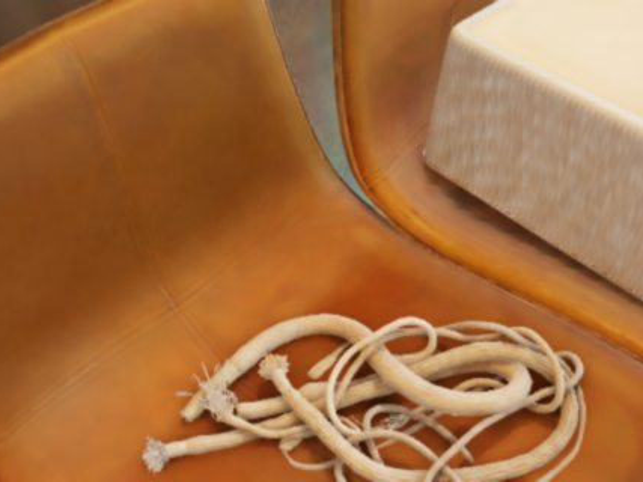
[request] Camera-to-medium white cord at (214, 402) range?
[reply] 27.2 inches.
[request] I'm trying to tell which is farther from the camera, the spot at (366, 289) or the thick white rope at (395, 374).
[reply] The spot at (366, 289).
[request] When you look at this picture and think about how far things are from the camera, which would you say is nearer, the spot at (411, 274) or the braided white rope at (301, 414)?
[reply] The braided white rope at (301, 414).
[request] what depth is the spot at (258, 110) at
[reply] 28.8 inches.
